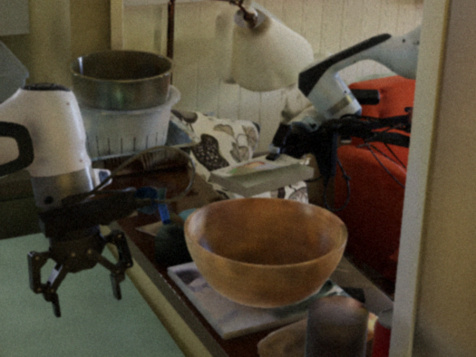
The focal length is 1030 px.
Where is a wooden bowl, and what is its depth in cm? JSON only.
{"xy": [258, 253], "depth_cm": 190.7}
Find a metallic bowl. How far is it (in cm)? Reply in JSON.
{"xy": [102, 81], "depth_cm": 221.1}
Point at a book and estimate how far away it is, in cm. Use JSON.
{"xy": [279, 169], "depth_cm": 227.9}
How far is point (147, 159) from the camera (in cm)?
232.1
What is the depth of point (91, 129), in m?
2.284
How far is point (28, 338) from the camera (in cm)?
197.1
